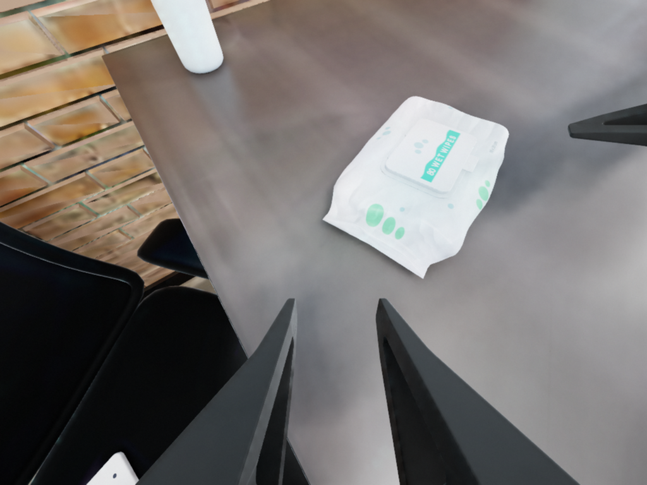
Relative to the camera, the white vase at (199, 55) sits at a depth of 36.0 centimetres.
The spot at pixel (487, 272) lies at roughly 23.5 centimetres from the camera.
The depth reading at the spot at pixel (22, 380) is 43.2 centimetres.
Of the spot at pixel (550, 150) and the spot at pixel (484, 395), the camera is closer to the spot at pixel (484, 395).
